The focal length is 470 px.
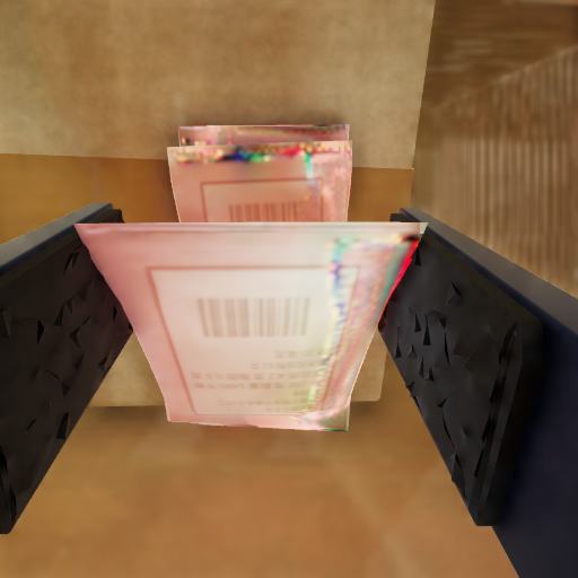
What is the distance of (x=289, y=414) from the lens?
126 mm

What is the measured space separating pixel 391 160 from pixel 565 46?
4.07 inches

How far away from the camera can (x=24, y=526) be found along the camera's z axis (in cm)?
13.1

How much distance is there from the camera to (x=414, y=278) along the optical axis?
73 mm

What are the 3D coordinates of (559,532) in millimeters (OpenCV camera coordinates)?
(23, 21, 40)

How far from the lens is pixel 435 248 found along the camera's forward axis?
6.6 cm

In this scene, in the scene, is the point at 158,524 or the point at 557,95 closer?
the point at 158,524

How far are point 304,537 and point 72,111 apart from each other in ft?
0.45

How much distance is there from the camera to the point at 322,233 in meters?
0.07

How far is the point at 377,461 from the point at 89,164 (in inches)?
5.30

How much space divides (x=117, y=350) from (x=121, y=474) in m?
0.09

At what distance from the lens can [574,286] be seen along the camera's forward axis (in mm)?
225

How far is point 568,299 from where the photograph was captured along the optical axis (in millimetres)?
46

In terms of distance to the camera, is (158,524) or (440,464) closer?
(158,524)

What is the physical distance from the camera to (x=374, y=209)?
150mm

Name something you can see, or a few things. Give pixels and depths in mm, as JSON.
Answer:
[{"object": "flat pink packet", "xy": [255, 322], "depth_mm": 81}]

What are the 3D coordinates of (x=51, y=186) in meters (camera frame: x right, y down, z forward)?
(-0.070, -0.030, 0.138)

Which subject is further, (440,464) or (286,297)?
(440,464)
